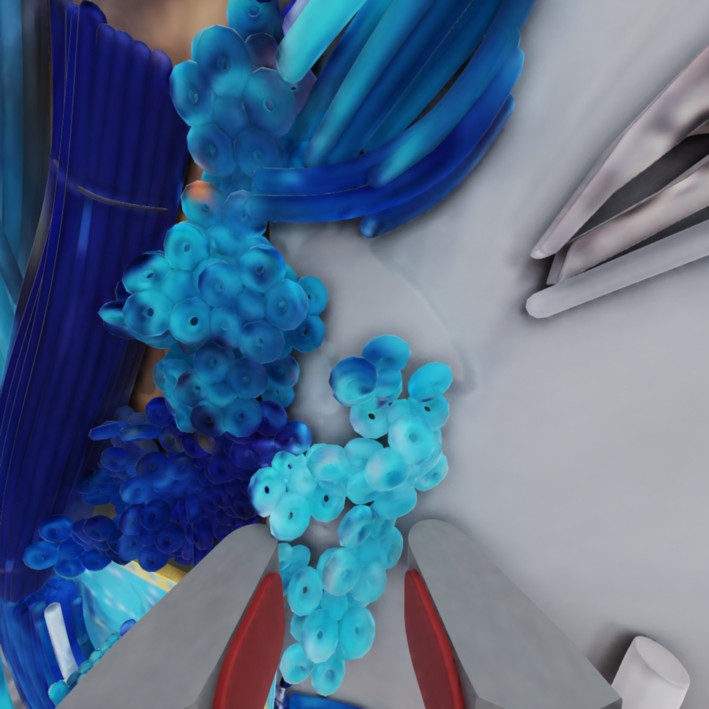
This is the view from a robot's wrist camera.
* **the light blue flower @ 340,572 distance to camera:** 92 mm
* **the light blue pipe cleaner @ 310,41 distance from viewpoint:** 64 mm
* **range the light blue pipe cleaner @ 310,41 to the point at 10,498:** 218 mm
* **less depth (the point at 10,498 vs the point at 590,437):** the point at 590,437
